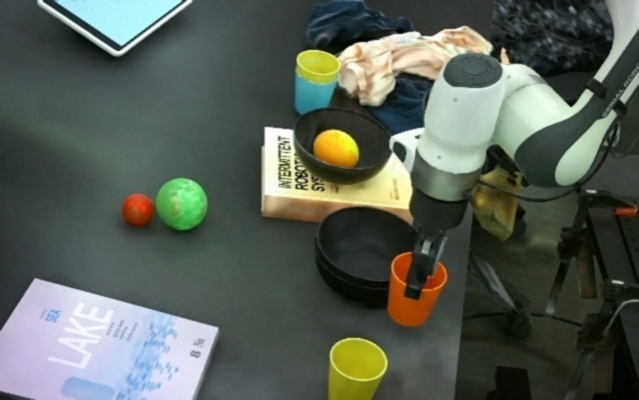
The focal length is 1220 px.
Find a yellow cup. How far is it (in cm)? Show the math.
Location: (345, 377)
Opposite edges: (329, 369), (386, 369)
Size in pixels = 386 − 329 = 57 px
Actual size ≈ 8.0 cm
Distance = focal length × actual size / size in pixels = 1220 × 8.0 / 57 = 171.2 cm
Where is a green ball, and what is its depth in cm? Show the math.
Location: (175, 204)
Opposite edges: (155, 204), (206, 204)
Size in pixels = 206 − 155 = 51 px
Actual size ≈ 7.8 cm
Distance = focal length × actual size / size in pixels = 1220 × 7.8 / 51 = 186.6 cm
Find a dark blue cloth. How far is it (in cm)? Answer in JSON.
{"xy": [334, 18], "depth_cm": 243.3}
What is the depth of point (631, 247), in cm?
193.9
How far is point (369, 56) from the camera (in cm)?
224.0
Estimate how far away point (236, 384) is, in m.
1.668
